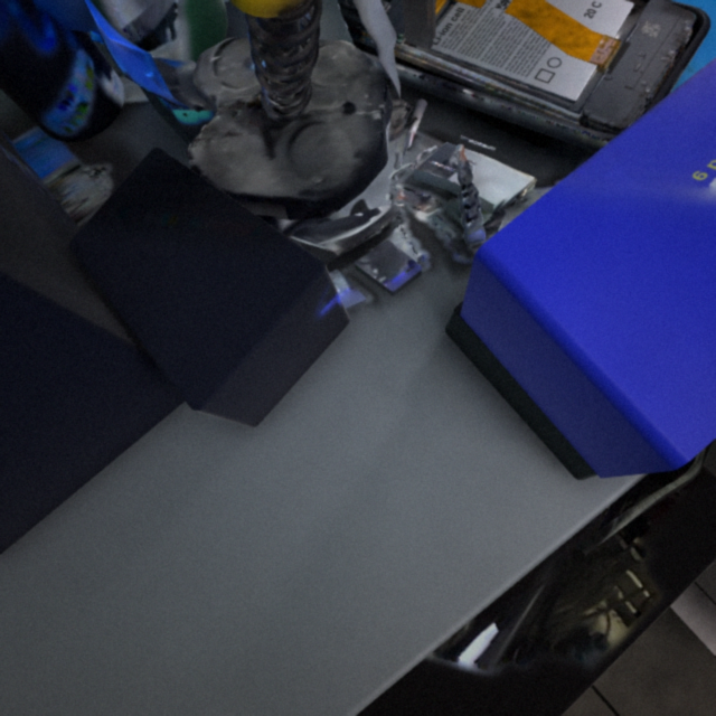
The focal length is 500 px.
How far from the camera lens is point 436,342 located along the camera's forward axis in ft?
0.755

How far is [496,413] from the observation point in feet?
0.720

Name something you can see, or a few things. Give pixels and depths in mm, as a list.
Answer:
- soldering iron stand (286, 129): 222 mm
- black box (233, 270): 180 mm

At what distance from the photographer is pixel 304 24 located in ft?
0.595

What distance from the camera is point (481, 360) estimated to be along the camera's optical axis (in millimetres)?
215

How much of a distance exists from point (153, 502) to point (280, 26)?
0.632 feet

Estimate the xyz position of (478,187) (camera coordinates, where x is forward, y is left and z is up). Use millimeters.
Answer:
(239, -57, 81)

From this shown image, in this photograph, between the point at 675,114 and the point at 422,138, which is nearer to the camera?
the point at 675,114

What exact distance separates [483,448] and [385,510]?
0.050m

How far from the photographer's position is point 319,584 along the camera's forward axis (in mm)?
208

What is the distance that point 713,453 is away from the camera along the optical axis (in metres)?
0.621

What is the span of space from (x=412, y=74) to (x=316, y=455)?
0.625 ft

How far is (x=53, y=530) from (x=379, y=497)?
0.479 ft

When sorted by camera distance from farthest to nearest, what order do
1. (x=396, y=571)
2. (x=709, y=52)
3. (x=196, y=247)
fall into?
(x=709, y=52), (x=396, y=571), (x=196, y=247)

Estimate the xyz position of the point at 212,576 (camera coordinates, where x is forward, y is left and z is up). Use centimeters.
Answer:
(21.3, 6.2, -9.2)

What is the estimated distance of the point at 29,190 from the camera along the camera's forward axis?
222mm

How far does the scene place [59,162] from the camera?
27.5 cm

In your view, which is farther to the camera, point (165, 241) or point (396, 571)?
point (396, 571)
